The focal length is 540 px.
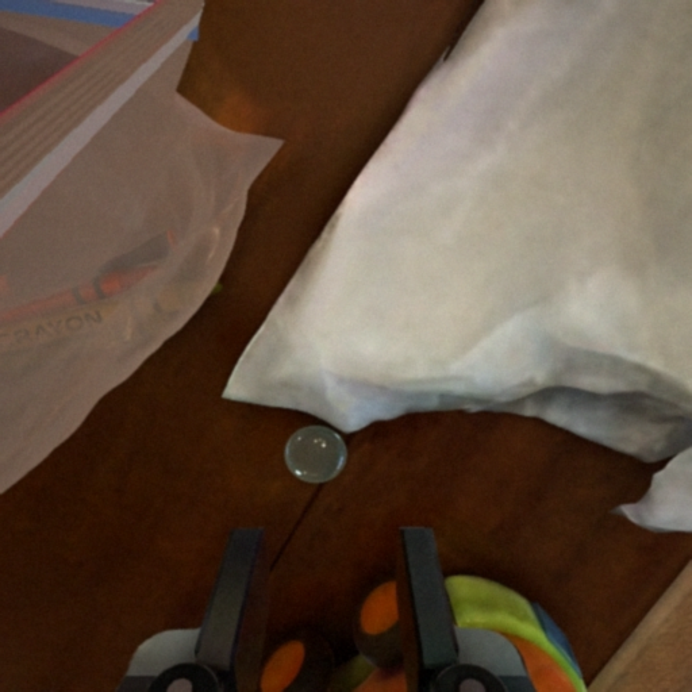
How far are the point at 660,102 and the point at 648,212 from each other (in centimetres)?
2.6

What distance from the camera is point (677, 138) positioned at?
13.0cm

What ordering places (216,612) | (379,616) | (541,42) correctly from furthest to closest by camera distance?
(379,616) > (541,42) > (216,612)

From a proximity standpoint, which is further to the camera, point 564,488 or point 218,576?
point 564,488

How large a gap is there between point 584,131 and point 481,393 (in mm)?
70

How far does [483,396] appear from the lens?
0.502 ft

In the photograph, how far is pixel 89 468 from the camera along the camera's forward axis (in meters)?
0.18

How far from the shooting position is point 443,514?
192 mm

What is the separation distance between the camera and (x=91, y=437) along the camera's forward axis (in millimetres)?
181

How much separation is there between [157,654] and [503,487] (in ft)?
0.42

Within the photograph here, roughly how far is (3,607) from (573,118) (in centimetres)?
24.5

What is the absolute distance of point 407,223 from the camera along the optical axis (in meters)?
0.14

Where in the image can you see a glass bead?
(330, 453)

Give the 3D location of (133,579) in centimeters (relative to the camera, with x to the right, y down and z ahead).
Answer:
(-7.7, 8.4, 19.7)

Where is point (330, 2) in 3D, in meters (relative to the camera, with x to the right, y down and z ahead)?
(-0.004, -0.092, 0.145)

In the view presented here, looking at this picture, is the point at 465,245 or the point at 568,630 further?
the point at 568,630

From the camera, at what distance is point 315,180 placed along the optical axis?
0.16 metres

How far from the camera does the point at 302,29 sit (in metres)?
0.15
